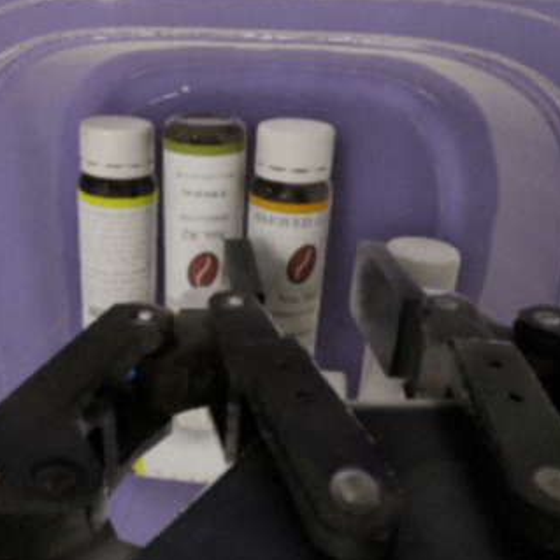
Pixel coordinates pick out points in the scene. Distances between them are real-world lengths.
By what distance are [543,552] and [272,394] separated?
0.126 feet

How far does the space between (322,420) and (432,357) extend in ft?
0.14

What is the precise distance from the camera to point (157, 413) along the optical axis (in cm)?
11.9

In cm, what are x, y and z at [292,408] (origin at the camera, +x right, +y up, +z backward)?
(0.2, -1.8, -8.6)

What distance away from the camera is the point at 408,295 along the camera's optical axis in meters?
0.14

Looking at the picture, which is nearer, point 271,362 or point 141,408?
point 271,362

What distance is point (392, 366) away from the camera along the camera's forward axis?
0.14m

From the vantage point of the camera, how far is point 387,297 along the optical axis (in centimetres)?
14.6

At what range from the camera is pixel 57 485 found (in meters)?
0.07

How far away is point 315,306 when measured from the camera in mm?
186

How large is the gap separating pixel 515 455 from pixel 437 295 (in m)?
0.06

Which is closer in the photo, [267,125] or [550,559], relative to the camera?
[550,559]

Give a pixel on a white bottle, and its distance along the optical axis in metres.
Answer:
(113,280), 0.178 metres

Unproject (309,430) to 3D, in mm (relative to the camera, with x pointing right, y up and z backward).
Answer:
(4, -20, -81)

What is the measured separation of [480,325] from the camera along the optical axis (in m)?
0.12

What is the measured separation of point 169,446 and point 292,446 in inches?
5.54

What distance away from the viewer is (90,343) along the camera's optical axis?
10.4cm

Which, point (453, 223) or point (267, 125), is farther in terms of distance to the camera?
point (453, 223)
